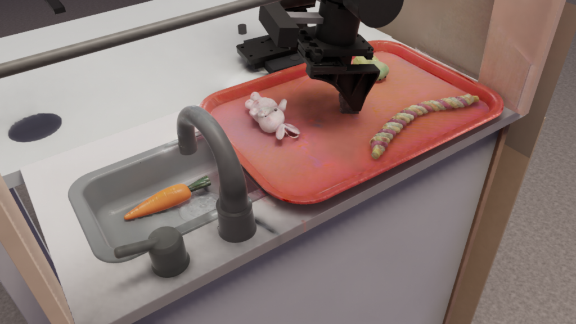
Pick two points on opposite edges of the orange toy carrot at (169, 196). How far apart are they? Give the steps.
Real span ≈ 12.6 cm
Edges: (124, 215), (210, 181)
Apparent span = √((210 - 124)² + (215 - 181)²) = 92 px
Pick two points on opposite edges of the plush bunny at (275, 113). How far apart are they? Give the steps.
Real span ≈ 5.2 cm
Edges: (260, 126), (286, 105)
Apparent span = √((286 - 260)² + (126 - 105)²) = 33 px
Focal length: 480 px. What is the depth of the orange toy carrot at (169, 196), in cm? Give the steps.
Depth = focal length · real span / apparent span = 480 · 12.6 / 92 = 65.7 cm
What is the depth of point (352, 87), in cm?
67.1
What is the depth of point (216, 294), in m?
0.56
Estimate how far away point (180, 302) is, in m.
0.53
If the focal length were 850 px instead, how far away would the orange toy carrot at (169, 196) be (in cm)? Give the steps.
Depth = focal length · real span / apparent span = 850 · 12.6 / 92 = 116.4 cm
